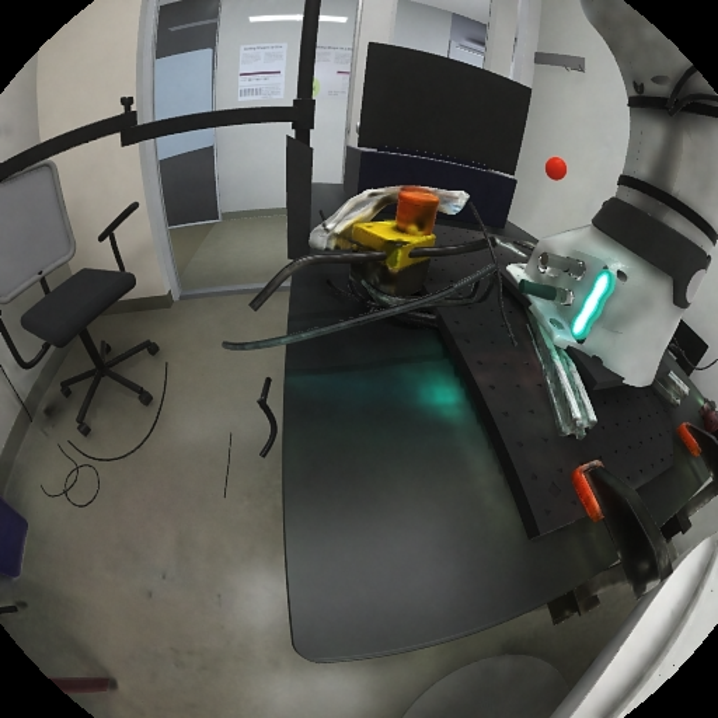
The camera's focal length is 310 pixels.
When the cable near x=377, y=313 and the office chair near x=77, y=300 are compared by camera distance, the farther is the office chair.
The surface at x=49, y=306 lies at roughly 29.9 inches from the camera.
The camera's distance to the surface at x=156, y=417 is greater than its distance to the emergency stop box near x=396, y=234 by 30.9 inches.
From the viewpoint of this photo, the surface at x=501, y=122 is 19.7 inches away.
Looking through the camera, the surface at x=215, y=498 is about 34.3 inches away.
